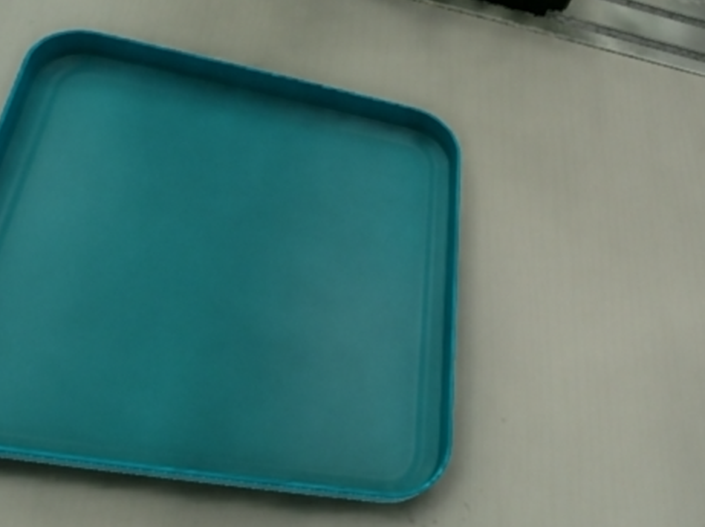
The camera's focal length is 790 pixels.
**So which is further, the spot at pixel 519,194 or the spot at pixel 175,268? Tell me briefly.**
I'd go with the spot at pixel 519,194.

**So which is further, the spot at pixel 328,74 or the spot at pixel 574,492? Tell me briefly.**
I'd go with the spot at pixel 328,74.

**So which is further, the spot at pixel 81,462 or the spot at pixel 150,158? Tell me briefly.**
I'd go with the spot at pixel 150,158.

